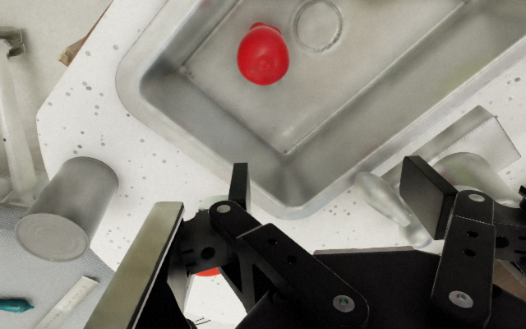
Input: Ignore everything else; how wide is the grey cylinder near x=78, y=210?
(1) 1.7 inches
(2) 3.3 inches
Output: (1)
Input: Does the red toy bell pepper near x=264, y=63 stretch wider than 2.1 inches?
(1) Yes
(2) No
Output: (2)
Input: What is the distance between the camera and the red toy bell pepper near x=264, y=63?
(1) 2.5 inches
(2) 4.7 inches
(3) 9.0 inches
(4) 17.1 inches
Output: (3)
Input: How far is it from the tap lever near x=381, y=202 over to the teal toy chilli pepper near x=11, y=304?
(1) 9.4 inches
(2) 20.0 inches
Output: (2)
